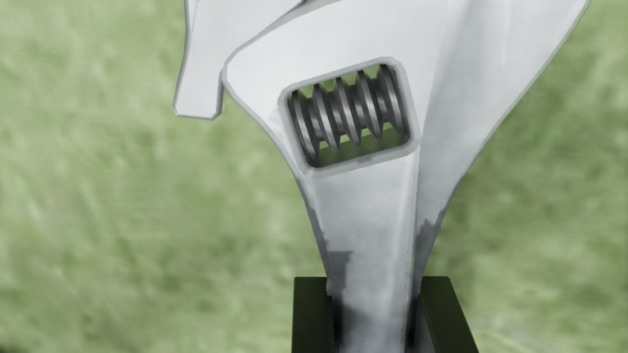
Query: Estimate the distance between the camera and the spot at column 507, row 73. [cm] No need to be exact. Say it as you would aloud.
Result: Nine centimetres
Query: If I'm looking through this camera, how far away is the spot at column 467, row 306 in cm? No need to be exact. Say it as you would aloud.
Result: Sixteen centimetres
Query: Camera-to-spot at column 143, row 320 range in cm? No need to be exact. Say it as you would aloud.
Result: Nineteen centimetres
